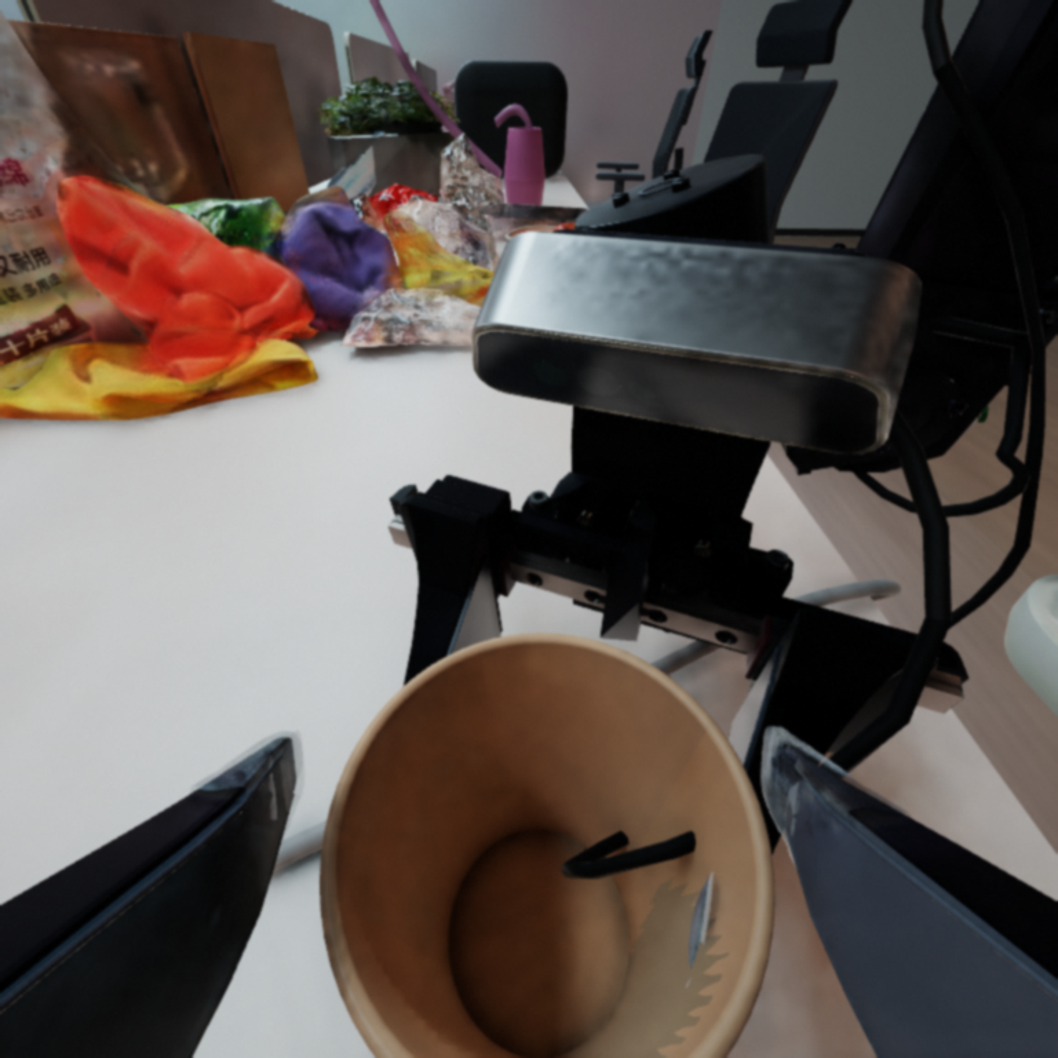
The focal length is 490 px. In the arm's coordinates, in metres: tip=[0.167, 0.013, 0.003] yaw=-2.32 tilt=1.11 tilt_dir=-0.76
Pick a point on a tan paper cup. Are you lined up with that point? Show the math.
Tan paper cup: pixel (655, 970)
Spot straight below the gripper: (528, 906)
Offset right in the image ≈ 0.028 m
Offset up in the image ≈ -0.019 m
Image right, in the arm's axes = (cos(yaw), sin(yaw)) = (cos(-2.32), sin(-2.32)) = (-0.681, -0.732)
Image up, in the arm's axes = (-sin(yaw), cos(yaw)) = (0.732, -0.681)
Move = offset right × image right + offset up × image up = 0.028 × (-0.681, -0.732) + (-0.019) × (0.732, -0.681) = (-0.033, -0.008) m
New position = tip + move = (0.167, 0.013) + (-0.033, -0.008) = (0.134, 0.005) m
Distance to move = √((-0.033)² + (-0.008)²) = 0.034 m
Lined up (within 0.02 m)? 0.034 ≥ 0.02, so no
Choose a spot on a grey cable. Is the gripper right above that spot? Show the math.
Grey cable: pixel (812, 598)
Spot straight below the gripper: (528, 906)
Offset right in the image ≈ 0.133 m
Offset up in the image ≈ 0.115 m
Image right, in the arm's axes = (cos(yaw), sin(yaw)) = (cos(-2.32), sin(-2.32)) = (-0.681, -0.732)
Image up, in the arm's axes = (-sin(yaw), cos(yaw)) = (0.732, -0.681)
Move = offset right × image right + offset up × image up = 0.133 × (-0.681, -0.732) + 0.115 × (0.732, -0.681) = (-0.006, -0.176) m
New position = tip + move = (0.167, 0.013) + (-0.006, -0.176) = (0.161, -0.163) m
Distance to move = √((-0.006)² + (-0.176)²) = 0.176 m
Lined up (within 0.02 m)? 0.176 ≥ 0.02, so no
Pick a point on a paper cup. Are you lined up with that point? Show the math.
Paper cup: pixel (542, 712)
Spot straight below the gripper: (528, 906)
Offset right in the image ≈ 0.003 m
Offset up in the image ≈ 0.029 m
Image right, in the arm's axes = (cos(yaw), sin(yaw)) = (cos(-2.32), sin(-2.32)) = (-0.681, -0.732)
Image up, in the arm's axes = (-sin(yaw), cos(yaw)) = (0.732, -0.681)
Move = offset right × image right + offset up × image up = 0.003 × (-0.681, -0.732) + 0.029 × (0.732, -0.681) = (0.019, -0.022) m
New position = tip + move = (0.167, 0.013) + (0.019, -0.022) = (0.186, -0.009) m
Distance to move = √(0.019² + (-0.022)²) = 0.029 m
Lined up (within 0.02 m)? 0.029 ≥ 0.02, so no
